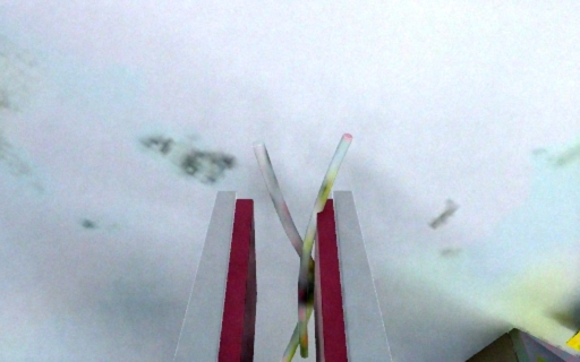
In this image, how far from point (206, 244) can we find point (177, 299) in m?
0.061

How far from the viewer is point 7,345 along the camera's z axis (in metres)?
0.172

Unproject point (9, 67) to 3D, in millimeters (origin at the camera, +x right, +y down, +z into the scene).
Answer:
(-53, -22, 129)

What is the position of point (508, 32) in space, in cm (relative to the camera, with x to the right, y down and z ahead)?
(4.0, -2.7, 12.5)

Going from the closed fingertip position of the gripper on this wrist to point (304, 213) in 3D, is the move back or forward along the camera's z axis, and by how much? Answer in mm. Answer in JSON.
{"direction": "forward", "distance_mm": 23}

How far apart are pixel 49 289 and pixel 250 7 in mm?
85

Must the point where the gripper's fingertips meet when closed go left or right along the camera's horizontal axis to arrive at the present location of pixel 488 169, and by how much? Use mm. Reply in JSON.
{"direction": "right", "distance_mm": 42}

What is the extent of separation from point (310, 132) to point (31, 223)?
6.6cm

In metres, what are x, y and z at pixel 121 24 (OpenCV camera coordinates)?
(-0.031, -0.029, 0.124)

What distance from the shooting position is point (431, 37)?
12.6 cm

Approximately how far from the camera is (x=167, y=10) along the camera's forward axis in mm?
123

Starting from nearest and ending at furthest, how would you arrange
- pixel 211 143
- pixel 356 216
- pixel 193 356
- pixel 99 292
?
1. pixel 193 356
2. pixel 356 216
3. pixel 211 143
4. pixel 99 292

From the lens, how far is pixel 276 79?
0.130 m

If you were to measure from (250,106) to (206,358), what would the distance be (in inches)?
2.34

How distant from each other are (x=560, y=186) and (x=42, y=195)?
0.363ft

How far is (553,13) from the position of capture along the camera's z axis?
0.123 meters

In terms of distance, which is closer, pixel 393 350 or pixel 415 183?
pixel 415 183

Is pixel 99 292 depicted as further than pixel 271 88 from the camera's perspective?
Yes

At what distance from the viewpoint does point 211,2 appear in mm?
122

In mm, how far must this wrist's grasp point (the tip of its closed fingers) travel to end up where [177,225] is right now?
35

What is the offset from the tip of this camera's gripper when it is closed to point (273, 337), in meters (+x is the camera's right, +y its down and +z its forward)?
(-0.003, 0.027, 0.045)

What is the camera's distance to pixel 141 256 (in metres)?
0.155

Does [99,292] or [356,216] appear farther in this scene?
[99,292]

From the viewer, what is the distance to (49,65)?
0.423ft

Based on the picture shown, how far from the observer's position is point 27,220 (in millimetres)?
150

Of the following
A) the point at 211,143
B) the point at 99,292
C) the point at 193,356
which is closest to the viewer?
the point at 193,356
